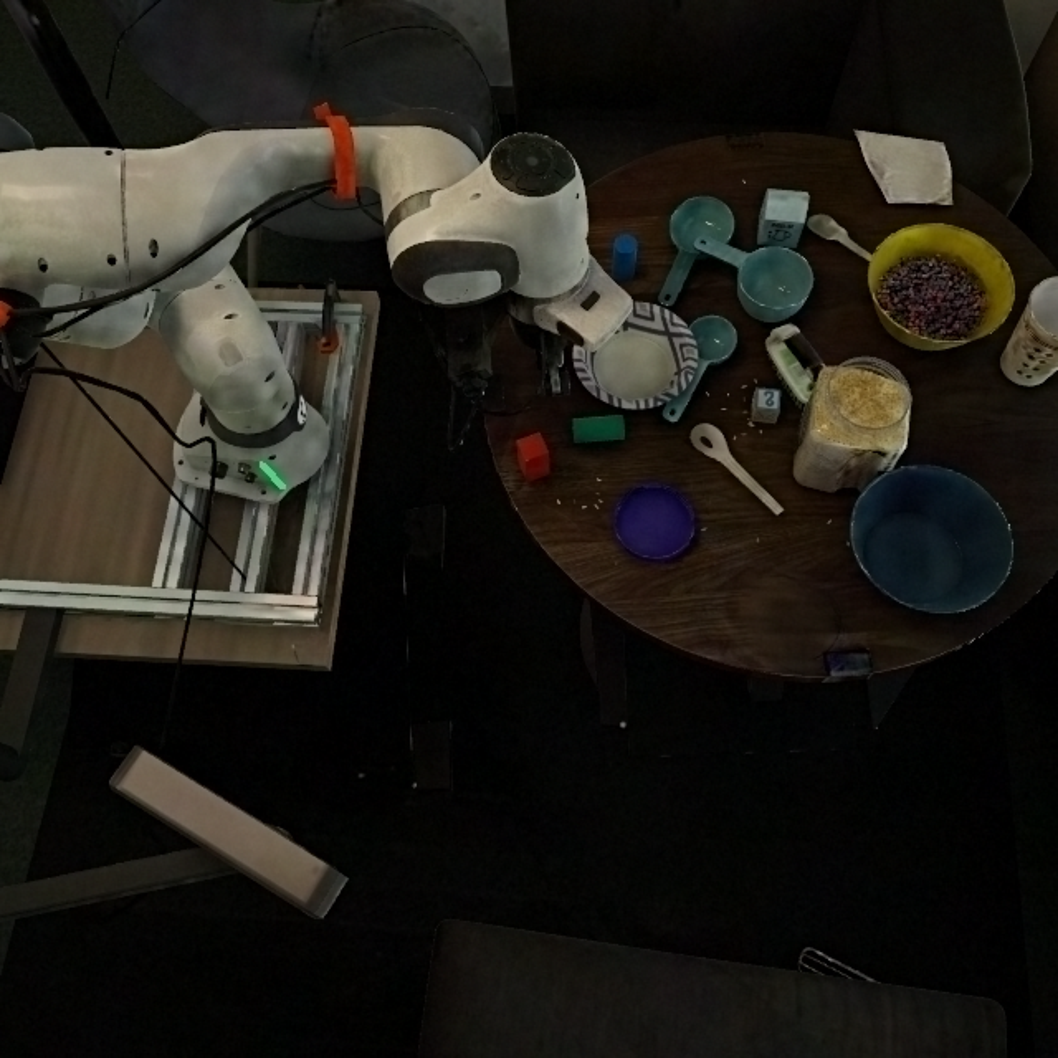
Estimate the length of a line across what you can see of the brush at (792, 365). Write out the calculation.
Physical span ≈ 5.5 cm
Opposite edges: (778, 375), (814, 350)
Span in pixels = √((814 - 778)² + (375 - 350)²) = 44 px
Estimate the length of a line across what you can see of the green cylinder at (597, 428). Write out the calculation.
Physical span ≈ 6.1 cm
Opposite edges: (573, 431), (624, 426)
Span in pixels = √((624 - 573)² + (431 - 426)²) = 51 px
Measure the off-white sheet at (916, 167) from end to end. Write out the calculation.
Physical span ≈ 10.8 cm
Opposite edges: (868, 166), (950, 168)
Span in pixels = √((950 - 868)² + (168 - 166)²) = 82 px
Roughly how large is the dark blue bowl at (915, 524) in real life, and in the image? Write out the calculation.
Physical span ≈ 17.4 cm
Opposite edges: (856, 501), (1006, 576)
Span in pixels = √((1006 - 856)² + (576 - 501)²) = 168 px
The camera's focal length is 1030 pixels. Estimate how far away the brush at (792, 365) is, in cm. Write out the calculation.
Depth = focal length · physical span / span in pixels = 1030 · 5.5 / 44 = 128.8 cm
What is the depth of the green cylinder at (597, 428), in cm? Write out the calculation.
Depth = focal length · physical span / span in pixels = 1030 · 6.1 / 51 = 123.2 cm
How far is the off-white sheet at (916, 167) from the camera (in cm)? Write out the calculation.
Depth = focal length · physical span / span in pixels = 1030 · 10.8 / 82 = 135.7 cm
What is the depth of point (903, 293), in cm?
128.1
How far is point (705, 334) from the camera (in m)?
1.295
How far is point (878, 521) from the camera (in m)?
1.198
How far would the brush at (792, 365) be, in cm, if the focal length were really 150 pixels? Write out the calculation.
Depth = focal length · physical span / span in pixels = 150 · 5.5 / 44 = 18.8 cm
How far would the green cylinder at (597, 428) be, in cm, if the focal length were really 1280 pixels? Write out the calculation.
Depth = focal length · physical span / span in pixels = 1280 · 6.1 / 51 = 153.1 cm
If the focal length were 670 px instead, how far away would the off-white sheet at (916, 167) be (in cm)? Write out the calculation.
Depth = focal length · physical span / span in pixels = 670 · 10.8 / 82 = 88.2 cm
